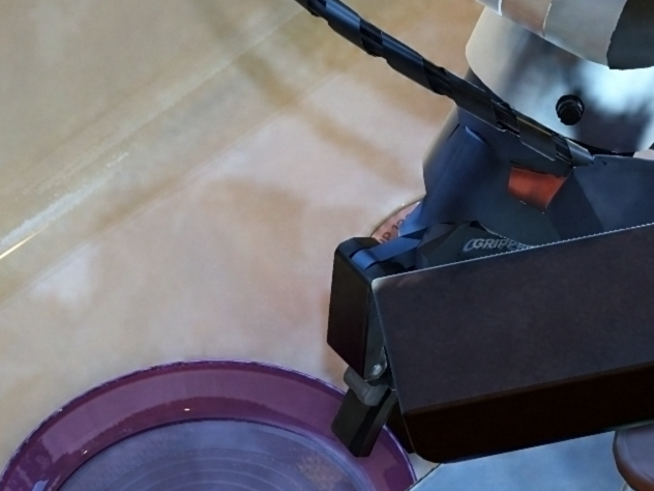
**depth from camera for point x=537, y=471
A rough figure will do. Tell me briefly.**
108 centimetres from the camera.

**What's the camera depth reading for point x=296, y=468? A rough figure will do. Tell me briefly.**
About 138 centimetres.

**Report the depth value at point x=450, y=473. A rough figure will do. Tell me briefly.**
I'd say 108 centimetres.

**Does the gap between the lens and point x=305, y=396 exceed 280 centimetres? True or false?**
False

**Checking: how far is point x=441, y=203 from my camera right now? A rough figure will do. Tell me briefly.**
It's about 130 centimetres away.

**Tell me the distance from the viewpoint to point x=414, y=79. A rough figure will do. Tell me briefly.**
About 123 centimetres.

